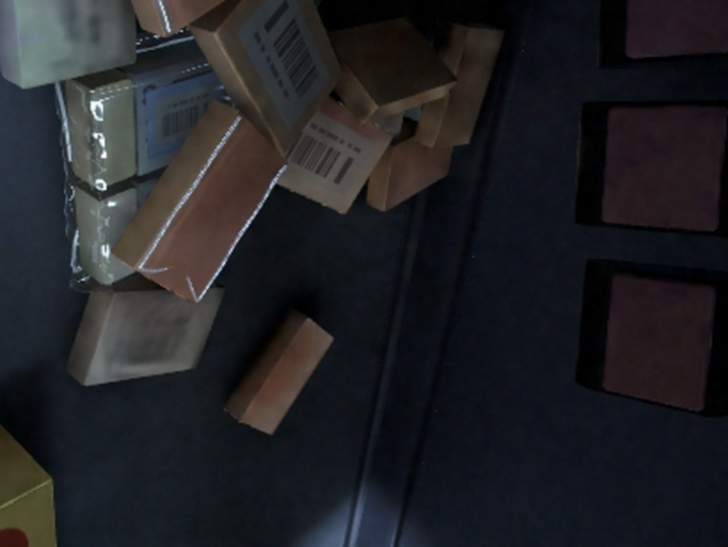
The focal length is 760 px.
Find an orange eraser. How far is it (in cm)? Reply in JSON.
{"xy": [231, 171], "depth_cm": 17.3}
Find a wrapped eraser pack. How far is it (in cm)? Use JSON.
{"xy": [103, 169], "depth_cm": 15.6}
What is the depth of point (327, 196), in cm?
21.6
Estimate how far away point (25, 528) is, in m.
0.160
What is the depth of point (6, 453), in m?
0.165
